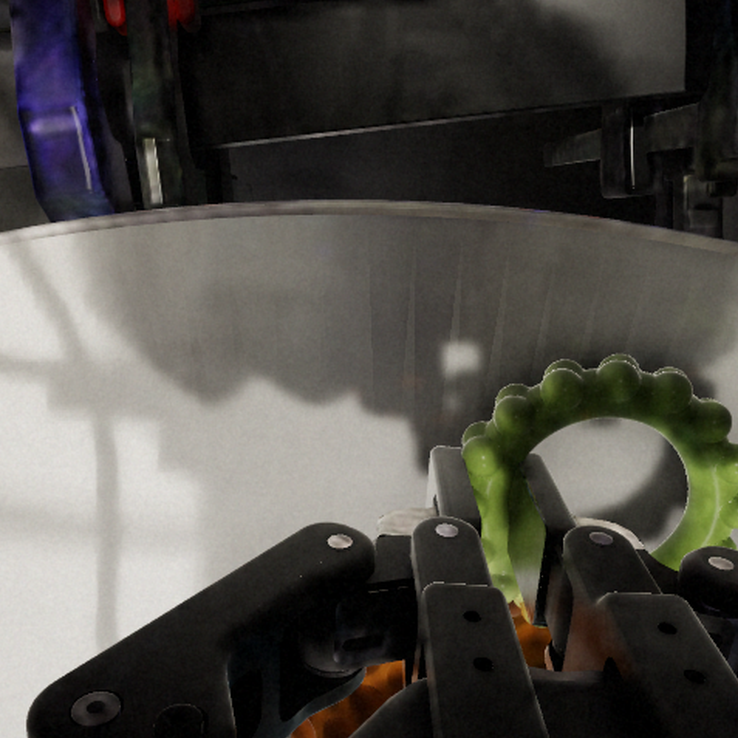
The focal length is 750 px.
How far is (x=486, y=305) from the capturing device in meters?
0.18

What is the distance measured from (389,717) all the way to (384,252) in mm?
109

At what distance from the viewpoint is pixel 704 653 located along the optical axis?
9.3cm

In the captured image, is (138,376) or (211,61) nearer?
(138,376)

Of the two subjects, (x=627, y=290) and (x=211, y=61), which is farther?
(x=211, y=61)

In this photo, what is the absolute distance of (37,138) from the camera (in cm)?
22.1

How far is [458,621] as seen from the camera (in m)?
0.10

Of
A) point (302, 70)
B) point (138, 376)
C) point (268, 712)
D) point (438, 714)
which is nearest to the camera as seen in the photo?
point (438, 714)

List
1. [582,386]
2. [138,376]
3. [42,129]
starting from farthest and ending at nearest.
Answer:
[42,129] → [138,376] → [582,386]

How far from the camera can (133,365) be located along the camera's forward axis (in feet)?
0.60

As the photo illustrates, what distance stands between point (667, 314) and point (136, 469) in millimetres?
136

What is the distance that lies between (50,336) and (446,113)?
0.16 m

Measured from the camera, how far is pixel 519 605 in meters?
0.18

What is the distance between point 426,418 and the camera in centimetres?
18.5

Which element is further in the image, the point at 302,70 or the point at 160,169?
the point at 302,70

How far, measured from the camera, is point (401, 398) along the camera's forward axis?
0.18 meters

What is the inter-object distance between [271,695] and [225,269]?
100 millimetres

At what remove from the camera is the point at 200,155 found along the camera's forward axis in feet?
1.01

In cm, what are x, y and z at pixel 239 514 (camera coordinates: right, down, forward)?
(-3.4, 3.8, 19.3)

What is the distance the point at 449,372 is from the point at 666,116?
163mm

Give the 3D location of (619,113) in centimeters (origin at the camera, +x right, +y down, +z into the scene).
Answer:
(10.3, -10.5, 30.8)

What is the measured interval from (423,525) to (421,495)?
62 mm

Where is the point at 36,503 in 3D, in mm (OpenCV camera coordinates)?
(-86, 35, 193)
